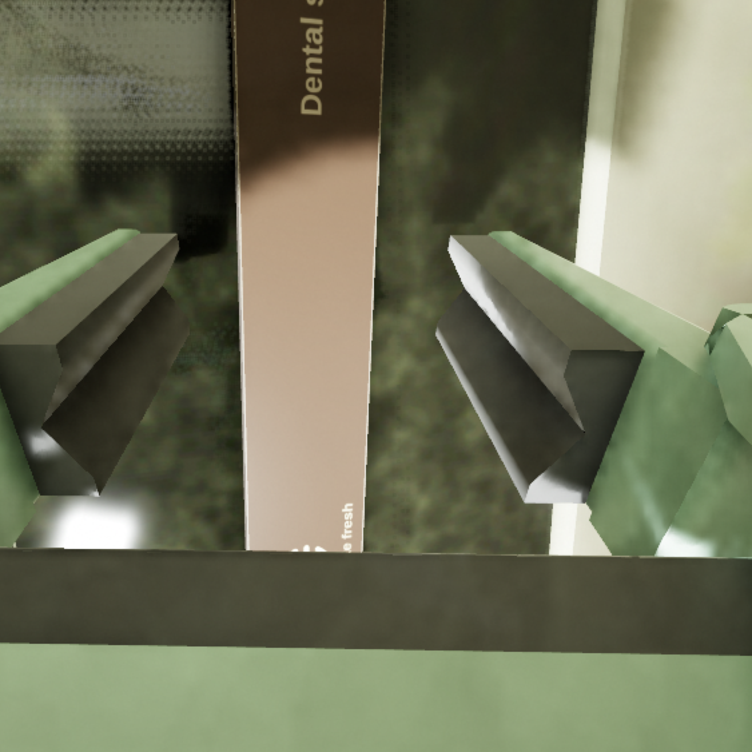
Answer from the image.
How far must you still advance to be level with the dark brown box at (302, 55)?
18 mm.
Looking through the wrist camera, do I go up or down to face the dark brown box head-on?
(A) up
(B) down
(A)
is point (751, 166) on the gripper's right side
(A) Yes
(B) No
(A)
For alignment with point (62, 118), how should the TCP move across and up or down in its own frame?
(A) 58 mm to the left, then 30 mm down
(B) 58 mm to the right, then 30 mm down
(C) 58 mm to the left, then 30 mm up
(D) 58 mm to the right, then 30 mm up
(C)
Is point (62, 118) beyond where the jaws end up after a 50 mm advance along their pointing direction?
(A) No
(B) Yes
(A)
